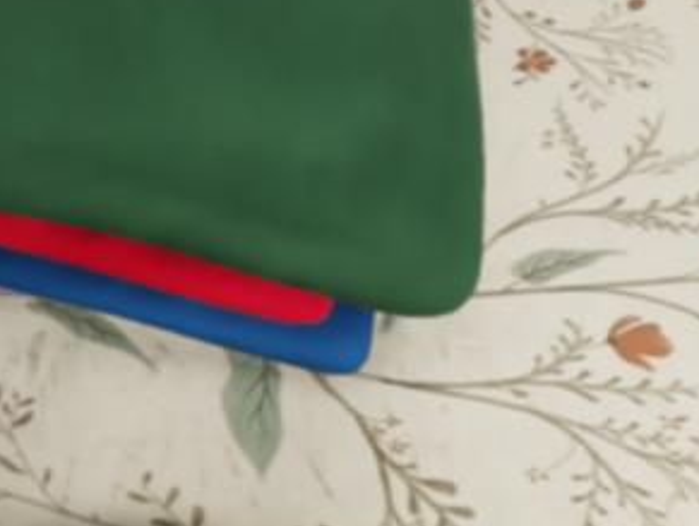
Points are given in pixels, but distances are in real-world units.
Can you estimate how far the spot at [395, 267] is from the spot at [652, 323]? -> about 8.3 centimeters
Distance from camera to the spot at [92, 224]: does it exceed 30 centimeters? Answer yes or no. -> no
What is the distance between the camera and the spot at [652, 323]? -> about 21.2 centimeters
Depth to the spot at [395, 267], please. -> about 16.4 centimeters
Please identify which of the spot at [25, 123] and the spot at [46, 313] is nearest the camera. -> the spot at [25, 123]
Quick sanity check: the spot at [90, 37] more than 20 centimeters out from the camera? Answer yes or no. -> no
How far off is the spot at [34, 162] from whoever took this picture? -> about 14.6 centimeters
